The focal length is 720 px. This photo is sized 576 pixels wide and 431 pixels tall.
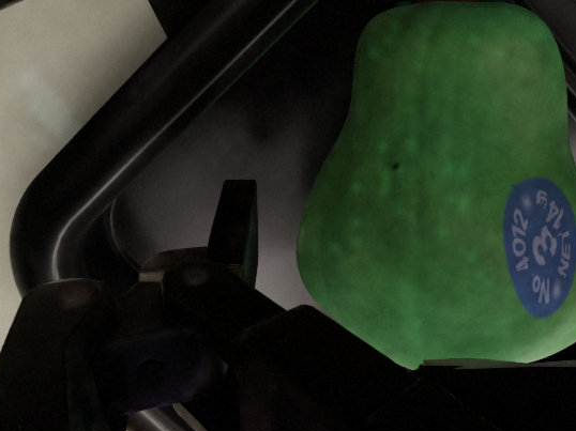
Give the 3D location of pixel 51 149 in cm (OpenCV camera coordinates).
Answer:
(-6.3, -1.8, 19.5)

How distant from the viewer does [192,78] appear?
0.500 feet

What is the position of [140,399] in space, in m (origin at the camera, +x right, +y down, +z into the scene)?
(-0.024, 0.030, 0.118)

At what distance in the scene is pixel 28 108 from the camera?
0.190 metres

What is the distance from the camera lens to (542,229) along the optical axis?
136 millimetres

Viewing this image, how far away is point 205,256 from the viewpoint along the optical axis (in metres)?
0.132

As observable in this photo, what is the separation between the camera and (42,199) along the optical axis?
16.8cm

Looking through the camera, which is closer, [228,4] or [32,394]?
[32,394]

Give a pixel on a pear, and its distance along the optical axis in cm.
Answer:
(466,156), 13.4 cm

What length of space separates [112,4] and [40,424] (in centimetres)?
12.0

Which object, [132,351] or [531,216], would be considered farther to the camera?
[531,216]

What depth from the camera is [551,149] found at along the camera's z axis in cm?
14.1

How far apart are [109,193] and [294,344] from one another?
85 millimetres

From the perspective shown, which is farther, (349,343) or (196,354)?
(196,354)

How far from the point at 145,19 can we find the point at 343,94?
53 mm

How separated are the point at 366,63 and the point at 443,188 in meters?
0.037

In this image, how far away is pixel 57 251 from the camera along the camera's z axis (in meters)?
0.172

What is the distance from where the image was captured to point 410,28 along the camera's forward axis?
146 mm
